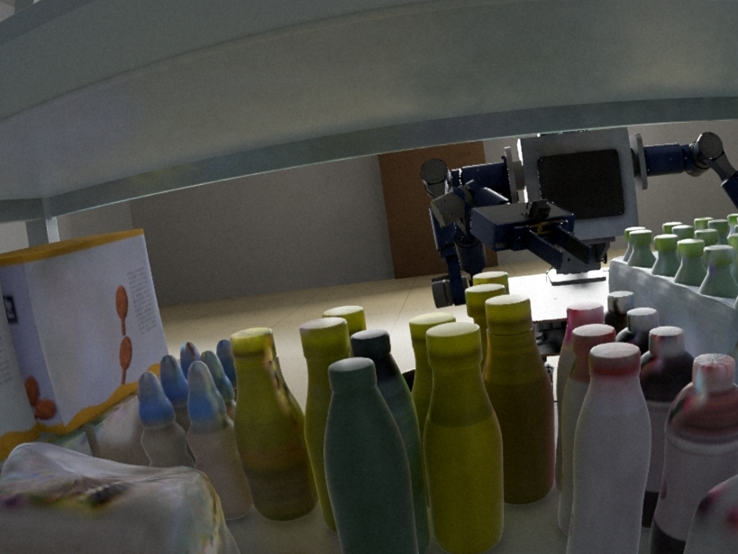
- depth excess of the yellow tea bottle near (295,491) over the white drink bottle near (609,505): 0.173 m.
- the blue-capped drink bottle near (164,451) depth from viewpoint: 0.473 m.
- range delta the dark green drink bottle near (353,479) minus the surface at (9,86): 0.146 m.
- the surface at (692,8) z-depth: 0.222 m.
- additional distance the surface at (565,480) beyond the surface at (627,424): 0.093 m.
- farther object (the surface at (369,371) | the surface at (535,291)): The surface at (535,291).
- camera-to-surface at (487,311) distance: 0.442 m.
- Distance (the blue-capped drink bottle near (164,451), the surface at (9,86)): 0.416 m.
